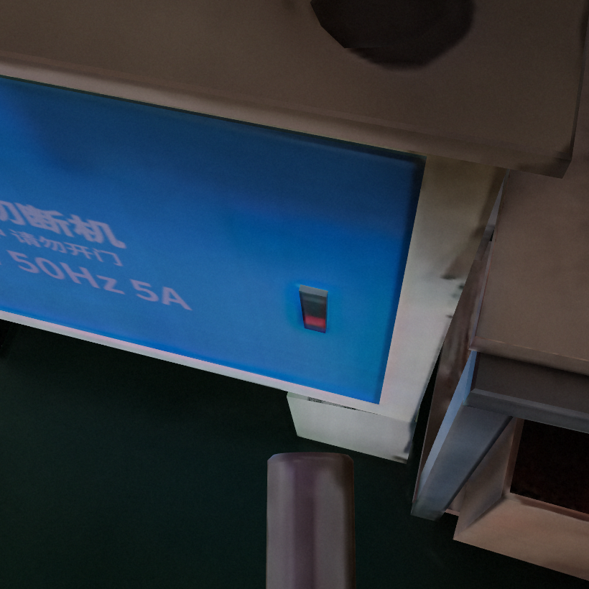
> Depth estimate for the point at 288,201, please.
47.3 centimetres from the camera.
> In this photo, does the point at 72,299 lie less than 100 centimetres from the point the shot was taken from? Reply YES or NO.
YES
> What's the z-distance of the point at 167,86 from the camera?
36.9 centimetres or so.
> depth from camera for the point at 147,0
Looks like 38.9 centimetres.
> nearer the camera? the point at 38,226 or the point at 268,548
It's the point at 268,548.
